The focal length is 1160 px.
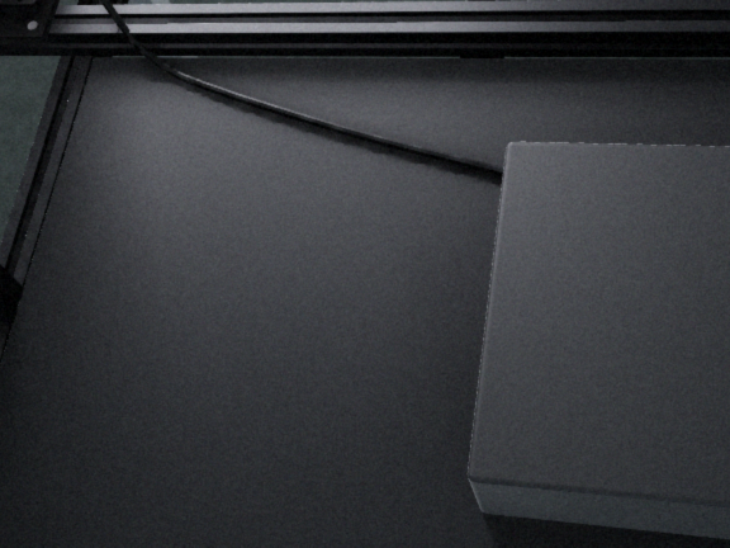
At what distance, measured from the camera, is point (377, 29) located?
0.882 metres

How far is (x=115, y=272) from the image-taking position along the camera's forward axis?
858 mm

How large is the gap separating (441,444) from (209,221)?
0.249 meters

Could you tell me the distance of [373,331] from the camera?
0.795 meters

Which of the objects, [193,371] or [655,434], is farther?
[193,371]

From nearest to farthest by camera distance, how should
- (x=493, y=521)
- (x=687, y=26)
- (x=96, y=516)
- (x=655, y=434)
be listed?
1. (x=655, y=434)
2. (x=493, y=521)
3. (x=96, y=516)
4. (x=687, y=26)

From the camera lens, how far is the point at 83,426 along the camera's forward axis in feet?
2.642

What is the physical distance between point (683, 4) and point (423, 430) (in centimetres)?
36.0

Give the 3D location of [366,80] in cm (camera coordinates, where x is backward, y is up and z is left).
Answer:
(-89.2, 14.9, -0.1)

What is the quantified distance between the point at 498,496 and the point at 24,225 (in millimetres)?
446

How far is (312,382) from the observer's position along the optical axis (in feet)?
2.582

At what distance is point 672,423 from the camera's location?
2.154 ft

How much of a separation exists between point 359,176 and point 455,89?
10.0 centimetres

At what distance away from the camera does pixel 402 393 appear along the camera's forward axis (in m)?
0.771

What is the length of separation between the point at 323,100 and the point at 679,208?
0.985 ft

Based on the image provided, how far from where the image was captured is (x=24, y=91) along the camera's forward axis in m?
1.937

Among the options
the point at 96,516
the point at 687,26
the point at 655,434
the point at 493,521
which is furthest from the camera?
the point at 687,26

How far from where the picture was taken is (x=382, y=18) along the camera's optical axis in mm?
892

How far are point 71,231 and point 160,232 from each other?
0.073 metres

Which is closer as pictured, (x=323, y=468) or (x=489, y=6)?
(x=323, y=468)

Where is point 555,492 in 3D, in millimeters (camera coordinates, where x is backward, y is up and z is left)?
(-657, -123, -108)

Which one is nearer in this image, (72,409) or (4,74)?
(72,409)

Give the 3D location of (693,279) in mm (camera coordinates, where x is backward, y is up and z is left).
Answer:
(-693, -3, -195)
